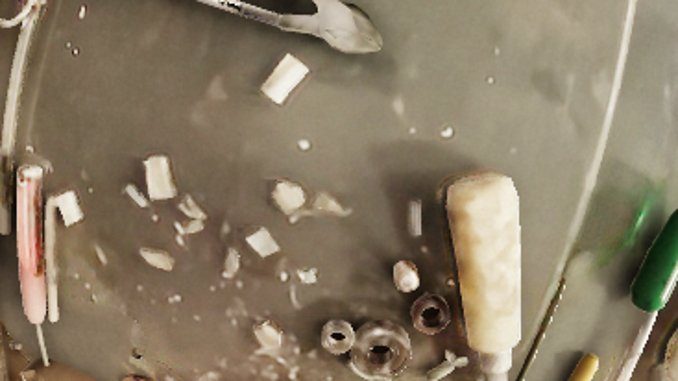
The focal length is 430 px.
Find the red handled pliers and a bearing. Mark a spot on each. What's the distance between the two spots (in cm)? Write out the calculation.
Red handled pliers: at (329, 21), depth ≈ 15.6 cm
Bearing: at (366, 337), depth ≈ 20.7 cm
Gap across the image ≈ 13.7 cm
Depth gap = 20.7 - 15.6 = 5.1 cm
Total distance = sqrt(gap across the image^2 + depth gap^2) = sqrt(13.7^2 + 5.1^2) = 14.6 cm
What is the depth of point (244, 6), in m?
0.156
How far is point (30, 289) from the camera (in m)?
0.196
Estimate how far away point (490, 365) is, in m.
0.198
